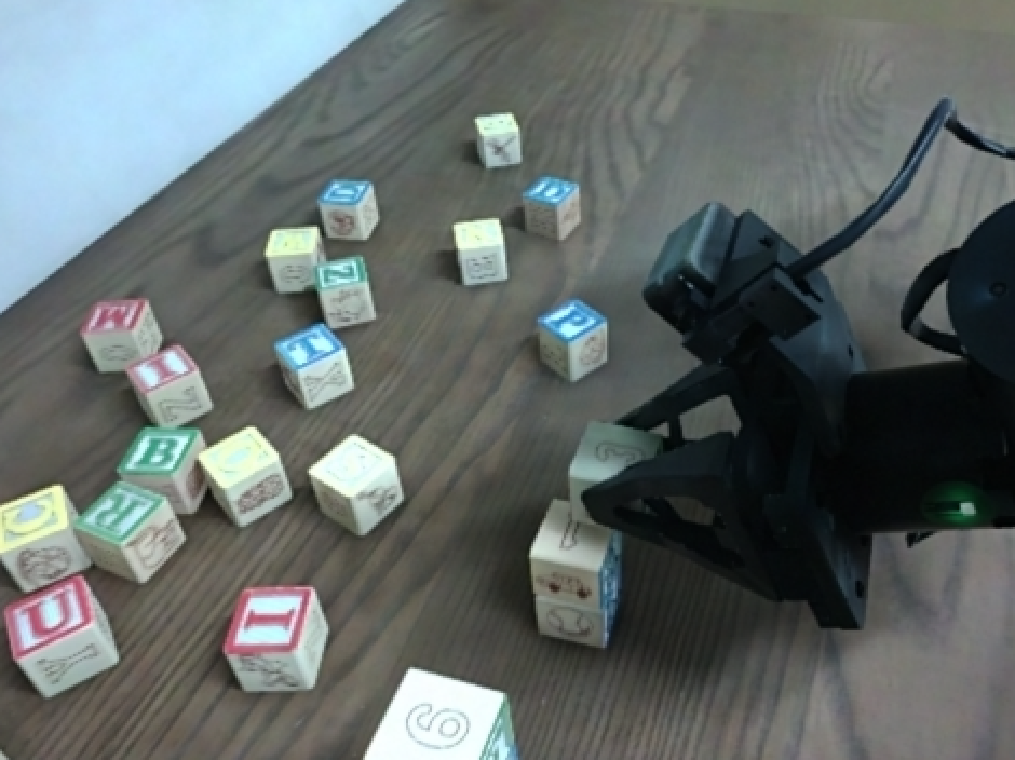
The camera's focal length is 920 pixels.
The block at (x=247, y=460) measures 0.037 meters across.
